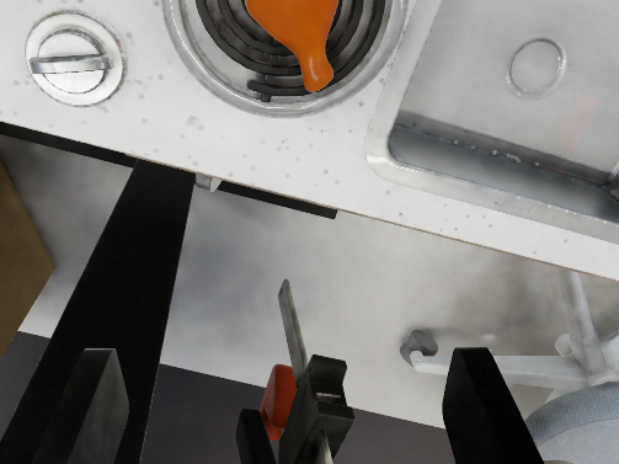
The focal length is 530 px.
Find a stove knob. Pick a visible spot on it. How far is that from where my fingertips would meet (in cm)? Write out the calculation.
Where the fingertips would meet: pixel (285, 348), depth ≈ 13.0 cm
Stove knob: pixel (79, 56), depth ≈ 28.1 cm
Forward = object depth - fingertip depth = 28.1 - 13.0 = 15.1 cm
Right of the fingertips ≈ -11.1 cm
Down from the fingertips ≈ -10.7 cm
Straight-line distance = √(forward² + right² + down²) = √(15.1² + (-11.1)² + (-10.7)²) = 21.6 cm
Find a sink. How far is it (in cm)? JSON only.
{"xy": [566, 107], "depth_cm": 40.5}
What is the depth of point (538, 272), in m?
1.07
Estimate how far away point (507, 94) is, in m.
0.40
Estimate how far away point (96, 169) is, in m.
0.90
